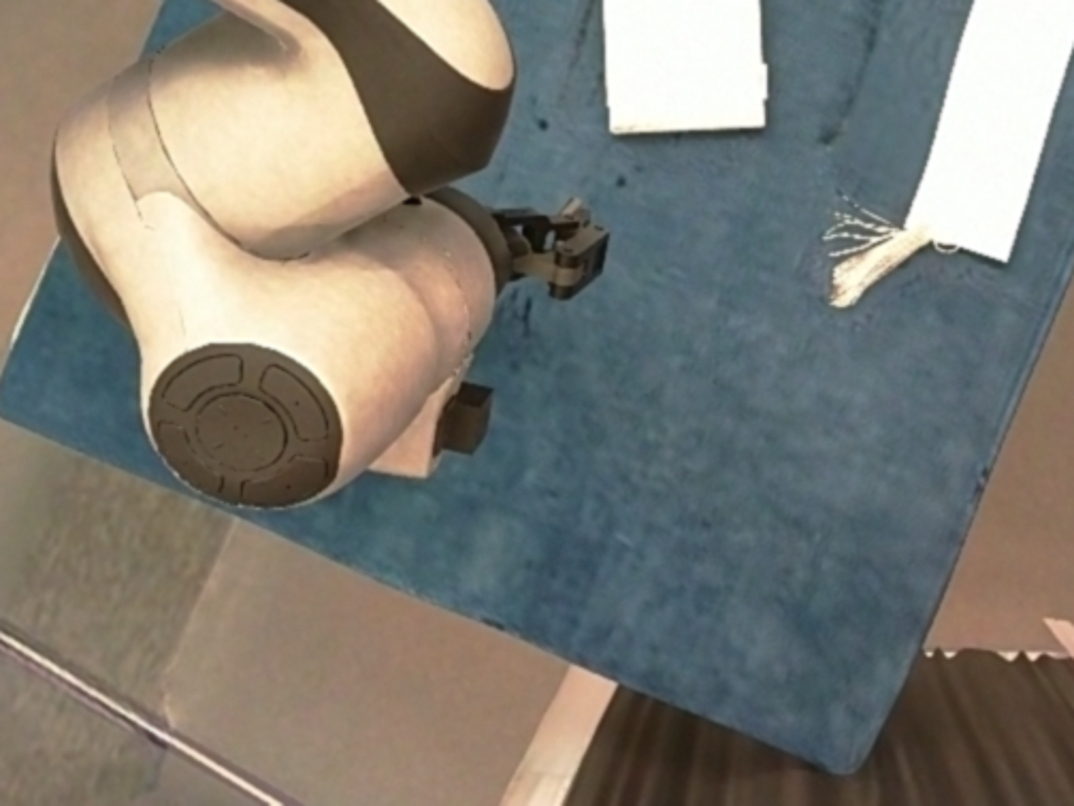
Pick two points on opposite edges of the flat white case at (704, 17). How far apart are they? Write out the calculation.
True size ≈ 9.6 cm
Edges: (605, 22), (760, 15)
Apparent size = √((760 - 605)² + (22 - 15)²) = 155 px
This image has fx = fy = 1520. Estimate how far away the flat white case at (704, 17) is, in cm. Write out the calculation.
Depth = focal length · true size / apparent size = 1520 · 9.6 / 155 = 94.1 cm
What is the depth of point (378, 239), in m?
0.64
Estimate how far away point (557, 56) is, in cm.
96.3
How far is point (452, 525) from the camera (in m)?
0.94
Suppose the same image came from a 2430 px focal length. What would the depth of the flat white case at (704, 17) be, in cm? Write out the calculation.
Depth = focal length · true size / apparent size = 2430 · 9.6 / 155 = 150.5 cm
